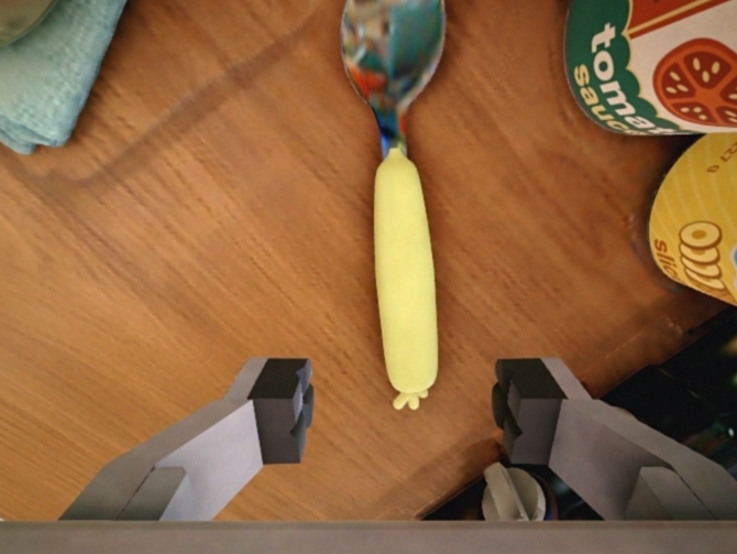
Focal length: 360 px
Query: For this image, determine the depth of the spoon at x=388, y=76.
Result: Approx. 11.4 cm
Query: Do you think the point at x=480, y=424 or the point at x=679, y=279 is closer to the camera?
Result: The point at x=679, y=279
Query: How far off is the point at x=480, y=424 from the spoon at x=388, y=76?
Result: Approx. 15.0 cm
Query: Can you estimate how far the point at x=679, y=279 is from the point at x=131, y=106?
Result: Approx. 20.5 cm
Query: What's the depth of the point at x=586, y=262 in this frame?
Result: Approx. 14.2 cm
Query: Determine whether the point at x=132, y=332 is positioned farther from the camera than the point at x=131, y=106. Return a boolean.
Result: True
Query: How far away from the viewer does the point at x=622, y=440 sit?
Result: Approx. 6.1 cm
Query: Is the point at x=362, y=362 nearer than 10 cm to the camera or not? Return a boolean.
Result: False
